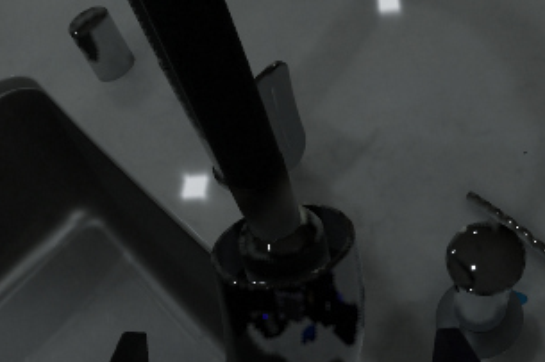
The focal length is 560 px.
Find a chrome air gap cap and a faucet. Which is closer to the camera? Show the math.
Chrome air gap cap: pixel (100, 41), depth ≈ 50.3 cm
Faucet: pixel (318, 329), depth ≈ 12.3 cm
Comparison: 12.3 < 50.3
Closer to the camera: faucet
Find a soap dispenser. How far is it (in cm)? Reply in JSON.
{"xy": [485, 263], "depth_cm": 23.3}
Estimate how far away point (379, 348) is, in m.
0.303
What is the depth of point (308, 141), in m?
0.416
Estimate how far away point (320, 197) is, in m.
0.382
